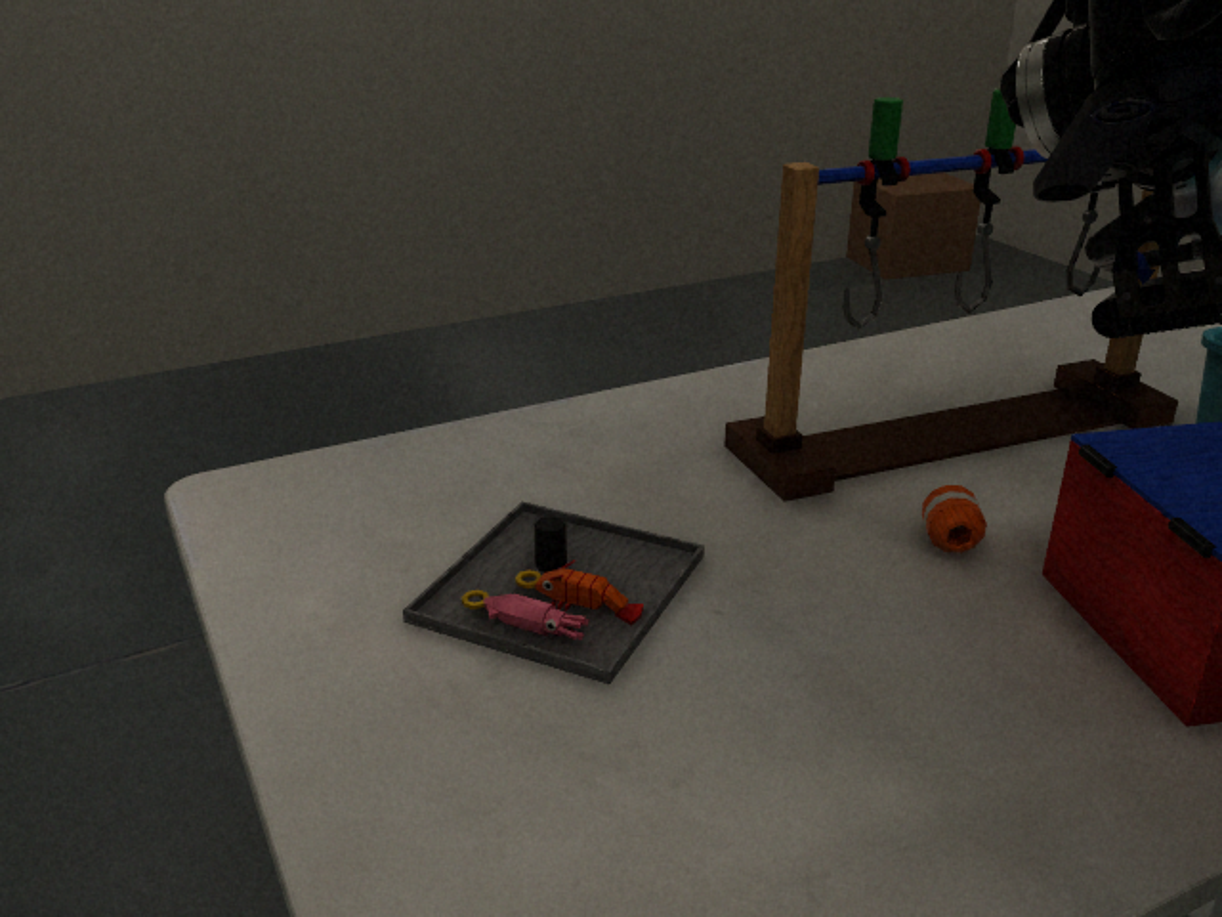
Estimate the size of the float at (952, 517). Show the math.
True span ≈ 4.0 cm
Opposite edges: (939, 487), (966, 549)
Span in the image = √((966 − 939)² + (549 − 487)²) = 68 px
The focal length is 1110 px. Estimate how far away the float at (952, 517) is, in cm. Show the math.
Depth = focal length × true span ÷ span in the image = 1110 × 4.0 ÷ 68 = 65.3 cm
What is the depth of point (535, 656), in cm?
55.5
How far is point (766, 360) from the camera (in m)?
0.912
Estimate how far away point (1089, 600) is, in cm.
58.5
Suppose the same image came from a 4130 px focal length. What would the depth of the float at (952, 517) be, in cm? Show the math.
Depth = focal length × true span ÷ span in the image = 4130 × 4.0 ÷ 68 = 242.9 cm
